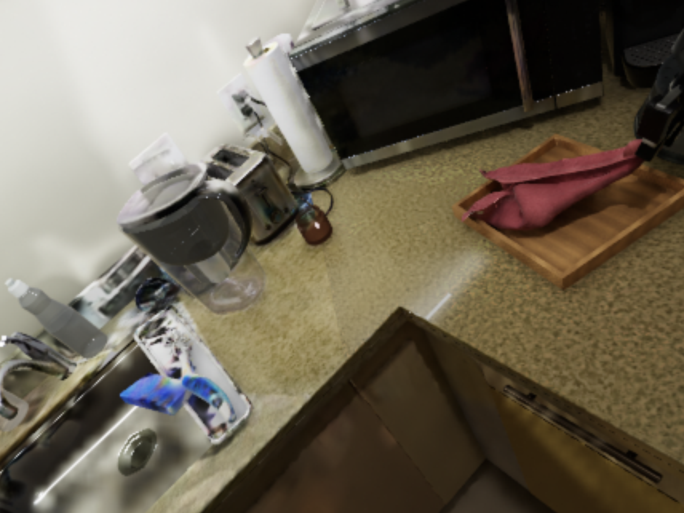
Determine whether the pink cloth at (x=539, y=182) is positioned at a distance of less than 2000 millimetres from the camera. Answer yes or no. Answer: Yes.
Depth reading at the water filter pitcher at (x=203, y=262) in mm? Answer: 818
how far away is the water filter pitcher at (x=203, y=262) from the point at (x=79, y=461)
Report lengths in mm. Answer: 639
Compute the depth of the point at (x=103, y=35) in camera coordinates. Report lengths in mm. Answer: 954
